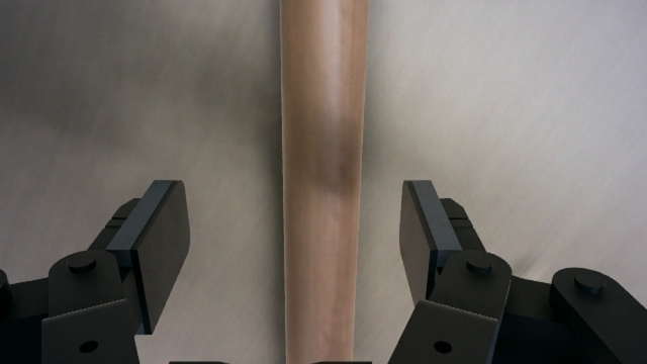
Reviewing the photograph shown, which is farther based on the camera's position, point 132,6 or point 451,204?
point 132,6

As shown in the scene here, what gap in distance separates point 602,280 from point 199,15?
0.130m

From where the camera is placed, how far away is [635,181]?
0.186 metres

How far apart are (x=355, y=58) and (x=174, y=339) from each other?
13.8 cm

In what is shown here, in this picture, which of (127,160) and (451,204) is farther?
(127,160)

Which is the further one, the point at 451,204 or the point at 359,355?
the point at 359,355

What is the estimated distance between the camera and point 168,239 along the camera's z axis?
0.130 meters

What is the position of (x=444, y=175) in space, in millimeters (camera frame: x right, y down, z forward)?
(42, -2, 185)

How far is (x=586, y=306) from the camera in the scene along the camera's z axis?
3.58 inches

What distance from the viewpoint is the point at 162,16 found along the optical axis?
16.4cm

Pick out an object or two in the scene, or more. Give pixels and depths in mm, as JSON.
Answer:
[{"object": "wooden rolling pin", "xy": [307, 124], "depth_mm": 153}]

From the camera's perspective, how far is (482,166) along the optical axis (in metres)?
0.184

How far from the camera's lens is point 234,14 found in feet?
0.536

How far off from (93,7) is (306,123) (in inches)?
2.95

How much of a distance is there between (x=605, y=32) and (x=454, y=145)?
0.056m

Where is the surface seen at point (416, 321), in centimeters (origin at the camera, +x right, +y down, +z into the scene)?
(1.4, 2.1, 8.0)

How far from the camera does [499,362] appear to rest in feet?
0.336

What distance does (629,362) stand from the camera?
0.079 m
